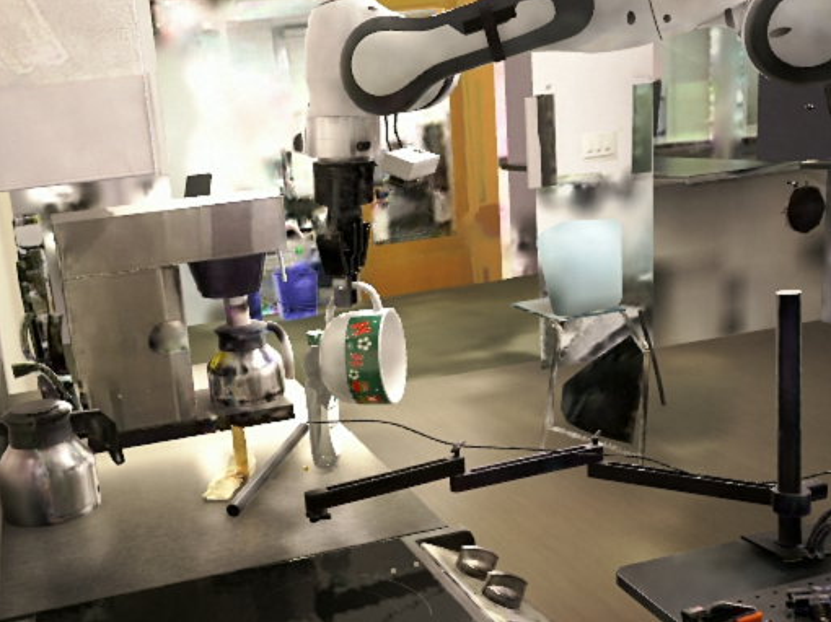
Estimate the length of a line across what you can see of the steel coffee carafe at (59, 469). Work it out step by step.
True span ~ 20.5 cm
Edges: (44, 399), (71, 520)
Span in pixels = sqrt((71 - 44)**2 + (520 - 399)**2) = 124 px
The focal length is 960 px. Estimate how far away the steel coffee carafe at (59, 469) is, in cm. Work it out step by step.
Depth = focal length * true span / span in pixels = 960 * 20.5 / 124 = 158.7 cm
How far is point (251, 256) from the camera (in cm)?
188.0
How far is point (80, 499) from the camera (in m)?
1.549
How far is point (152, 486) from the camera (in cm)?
165.6
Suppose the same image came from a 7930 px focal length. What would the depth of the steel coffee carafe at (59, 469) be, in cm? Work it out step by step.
Depth = focal length * true span / span in pixels = 7930 * 20.5 / 124 = 1311.0 cm
